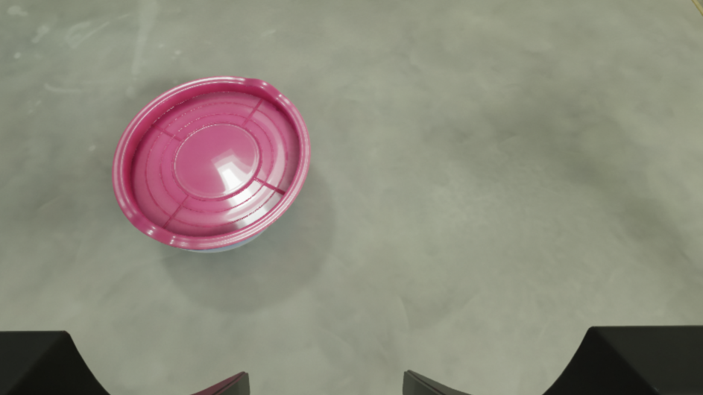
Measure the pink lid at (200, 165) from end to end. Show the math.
True size ≈ 17.5 cm
Opposite edges: (114, 194), (307, 130)
Size in the image = √((307 − 114)² + (194 − 130)²) = 203 px
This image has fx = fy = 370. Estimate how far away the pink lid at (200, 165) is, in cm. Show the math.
Depth = focal length × true size / size in the image = 370 × 17.5 / 203 = 31.9 cm
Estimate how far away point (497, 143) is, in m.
0.444
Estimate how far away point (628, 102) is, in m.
0.475
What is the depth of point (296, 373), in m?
0.328
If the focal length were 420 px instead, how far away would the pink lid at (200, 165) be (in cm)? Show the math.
Depth = focal length × true size / size in the image = 420 × 17.5 / 203 = 36.2 cm
